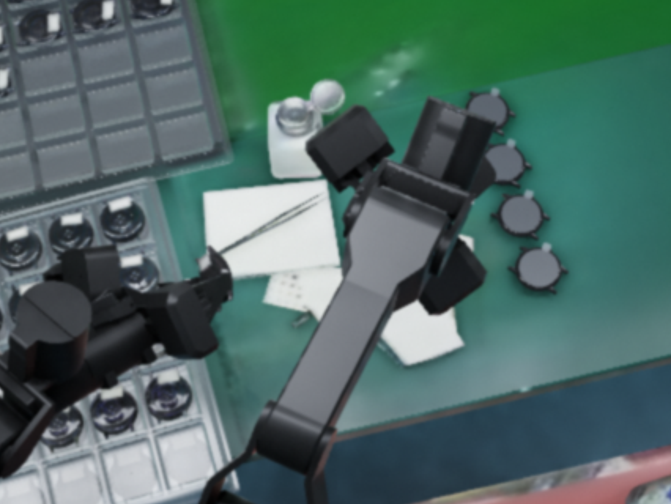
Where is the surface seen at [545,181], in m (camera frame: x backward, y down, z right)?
(-1.502, -0.071, 0.212)

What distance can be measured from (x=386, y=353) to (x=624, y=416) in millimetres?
846

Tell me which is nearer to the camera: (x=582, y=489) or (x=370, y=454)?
(x=582, y=489)

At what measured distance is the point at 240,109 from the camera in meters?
1.546

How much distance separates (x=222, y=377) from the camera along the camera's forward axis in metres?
1.431

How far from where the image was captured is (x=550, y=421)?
218.2 centimetres

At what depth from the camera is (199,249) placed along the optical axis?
1.479m

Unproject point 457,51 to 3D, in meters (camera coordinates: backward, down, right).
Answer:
(-1.568, -0.212, 0.129)

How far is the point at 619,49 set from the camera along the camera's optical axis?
1.567 m

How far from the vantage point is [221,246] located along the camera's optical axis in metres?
1.469

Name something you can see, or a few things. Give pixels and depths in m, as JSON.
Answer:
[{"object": "dark tray", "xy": [101, 133], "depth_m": 1.503}, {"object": "watch", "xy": [150, 5], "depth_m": 1.549}]

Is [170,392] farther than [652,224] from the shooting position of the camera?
No

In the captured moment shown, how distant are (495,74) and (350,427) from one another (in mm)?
412

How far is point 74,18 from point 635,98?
1.934ft

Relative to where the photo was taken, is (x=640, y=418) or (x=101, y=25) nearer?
(x=101, y=25)

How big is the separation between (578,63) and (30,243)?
59.7cm

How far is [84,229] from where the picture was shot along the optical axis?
1452 millimetres

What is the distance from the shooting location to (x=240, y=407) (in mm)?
1420
